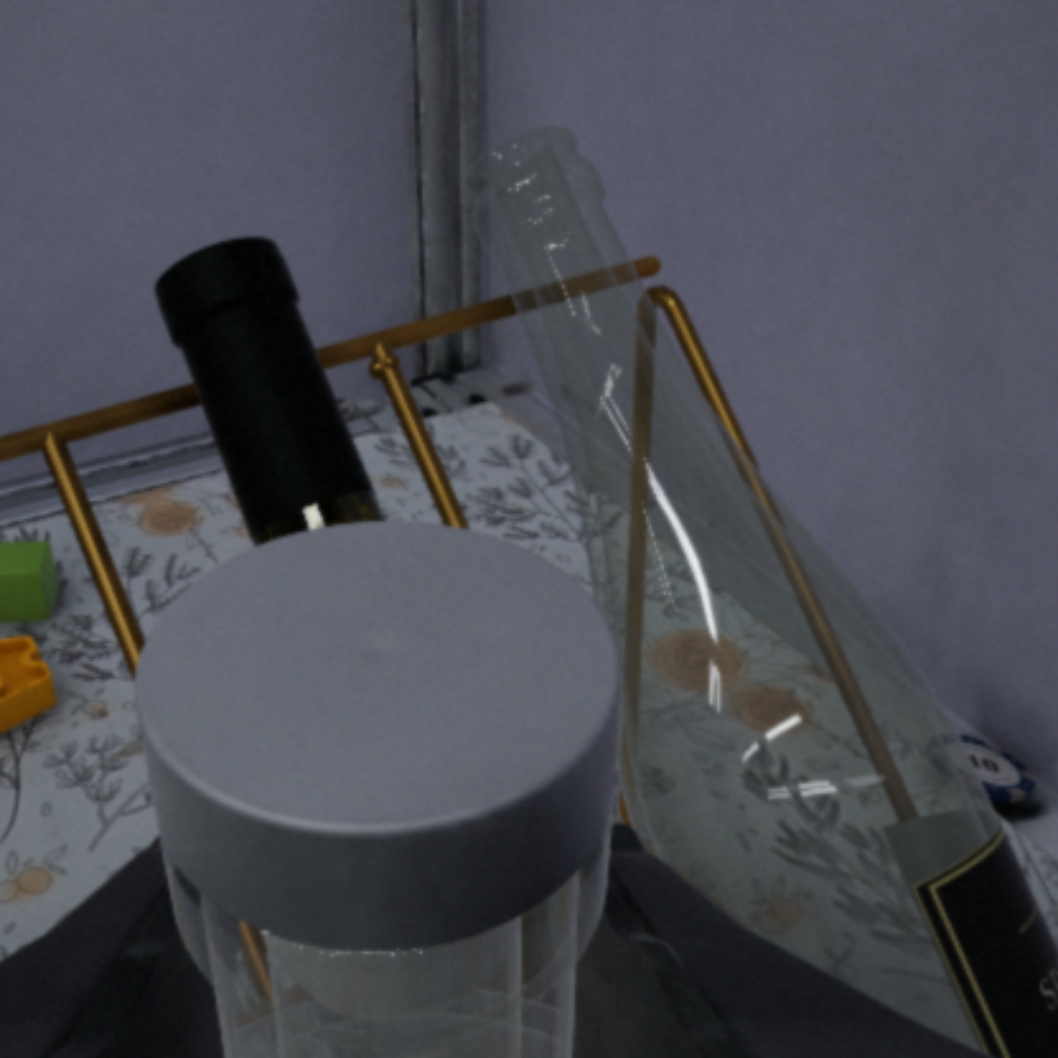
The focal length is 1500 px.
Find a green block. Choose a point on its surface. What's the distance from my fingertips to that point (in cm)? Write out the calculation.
Where the fingertips would meet: at (393, 797), depth: about 14.0 cm
Green block: at (13, 591), depth: about 62.3 cm
Forward = object depth - fingertip depth = 62.3 - 14.0 = 48.3 cm
Right of the fingertips: about -16.6 cm
Down from the fingertips: about -3.0 cm
Total distance = sqrt(forward^2 + right^2 + down^2) = sqrt(48.3^2 + (-16.6)^2 + (-3.0)^2) = 51.2 cm
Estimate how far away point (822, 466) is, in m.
0.611
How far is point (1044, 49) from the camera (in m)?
0.456
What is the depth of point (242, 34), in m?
0.743
